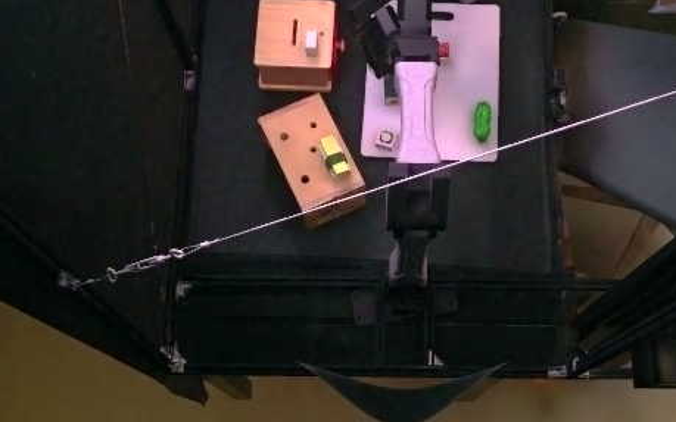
Between the wooden box at pixel (286, 16) and pixel (121, 62), the one lying at greater depth is the wooden box at pixel (286, 16).
Looking through the camera, the egg sushi at pixel (342, 171) is about 5 ft away.
The photo places pixel (221, 22) at a depth of 6 ft.
Pixel (92, 97) is at a depth of 4 ft.
Measured from the camera, pixel (654, 366) is 5 ft away.
The z-distance from the camera to pixel (389, 356) is 5 ft.
Measured from the camera, pixel (125, 353) is 4 ft away.
